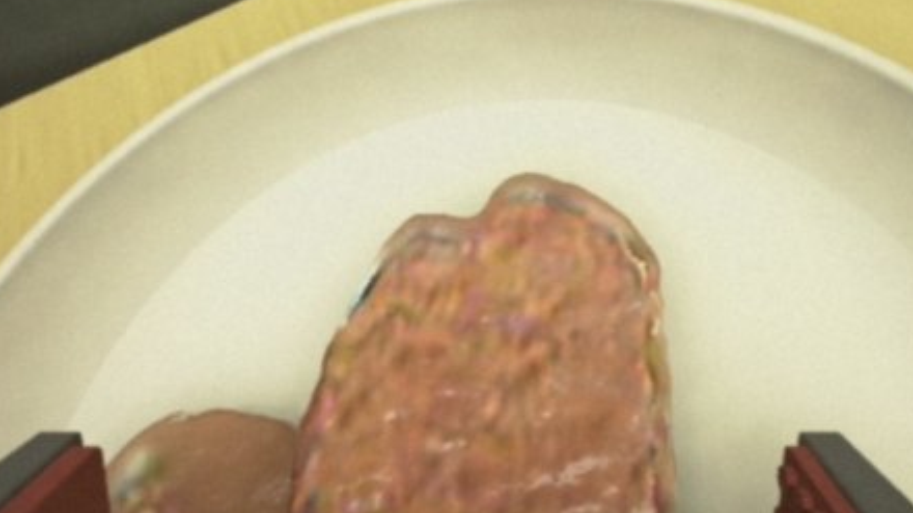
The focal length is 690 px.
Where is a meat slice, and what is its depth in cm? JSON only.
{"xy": [434, 484], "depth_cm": 10.8}
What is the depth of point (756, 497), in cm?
11.8
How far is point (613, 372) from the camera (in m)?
0.12
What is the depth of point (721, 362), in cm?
12.9
